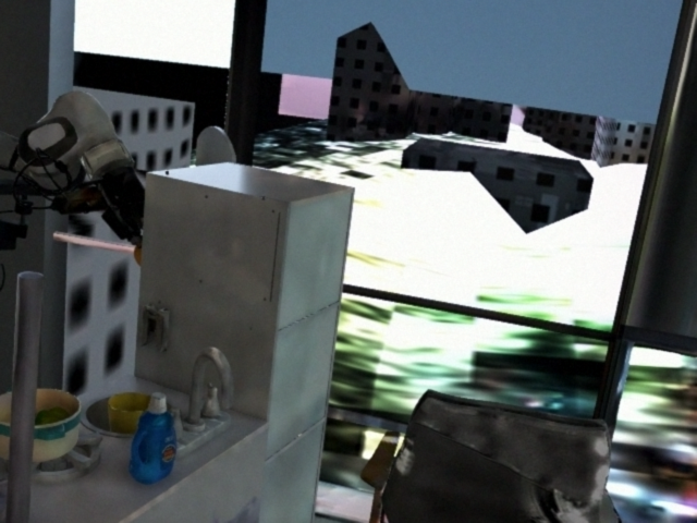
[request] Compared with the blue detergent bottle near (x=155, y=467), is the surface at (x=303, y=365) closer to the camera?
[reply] Nope.
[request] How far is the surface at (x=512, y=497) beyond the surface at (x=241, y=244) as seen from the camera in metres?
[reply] About 0.86m.
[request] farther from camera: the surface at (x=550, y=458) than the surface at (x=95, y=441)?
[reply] Yep.
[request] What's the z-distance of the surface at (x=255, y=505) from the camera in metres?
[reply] About 1.42m.
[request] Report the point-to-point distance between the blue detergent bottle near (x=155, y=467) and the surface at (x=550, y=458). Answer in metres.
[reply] About 1.29m.
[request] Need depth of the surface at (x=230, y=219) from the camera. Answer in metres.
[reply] About 1.36m.
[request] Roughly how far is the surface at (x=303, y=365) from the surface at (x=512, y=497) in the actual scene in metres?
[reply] About 0.99m.
